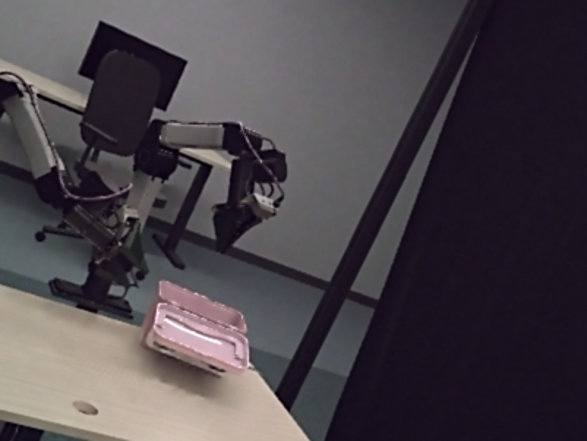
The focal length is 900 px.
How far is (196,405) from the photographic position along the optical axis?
1849 millimetres

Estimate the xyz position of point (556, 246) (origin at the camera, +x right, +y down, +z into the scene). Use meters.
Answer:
(0.790, 0.080, 2.727)

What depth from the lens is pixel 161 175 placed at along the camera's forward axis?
7.113ft

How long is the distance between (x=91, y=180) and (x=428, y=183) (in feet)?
5.756

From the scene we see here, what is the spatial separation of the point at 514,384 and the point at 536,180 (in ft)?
2.128

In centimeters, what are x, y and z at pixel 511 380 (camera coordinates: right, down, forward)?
(65.8, 48.2, 273.1)

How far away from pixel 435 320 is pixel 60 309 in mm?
1526

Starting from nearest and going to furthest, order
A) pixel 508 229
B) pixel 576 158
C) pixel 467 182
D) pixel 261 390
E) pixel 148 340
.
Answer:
pixel 148 340
pixel 261 390
pixel 576 158
pixel 508 229
pixel 467 182

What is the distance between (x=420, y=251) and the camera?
329.7 centimetres

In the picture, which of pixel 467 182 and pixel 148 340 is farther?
pixel 467 182

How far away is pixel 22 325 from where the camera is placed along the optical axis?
1823 mm

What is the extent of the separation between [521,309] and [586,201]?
1.267ft

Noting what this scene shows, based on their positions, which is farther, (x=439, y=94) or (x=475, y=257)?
(x=439, y=94)

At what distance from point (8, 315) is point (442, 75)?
1920 millimetres

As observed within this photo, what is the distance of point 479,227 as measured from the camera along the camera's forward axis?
3046 mm

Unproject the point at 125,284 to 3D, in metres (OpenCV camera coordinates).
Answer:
(-0.366, 0.140, 1.943)

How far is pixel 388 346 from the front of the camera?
3.331 m

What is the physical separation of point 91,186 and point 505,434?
5.004ft

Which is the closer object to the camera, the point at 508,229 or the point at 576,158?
the point at 576,158

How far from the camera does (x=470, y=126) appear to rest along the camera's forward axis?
10.515ft

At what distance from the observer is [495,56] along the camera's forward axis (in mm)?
3176

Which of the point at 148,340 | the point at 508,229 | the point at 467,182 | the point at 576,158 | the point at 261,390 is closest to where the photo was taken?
the point at 148,340

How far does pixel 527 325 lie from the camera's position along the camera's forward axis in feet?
8.967
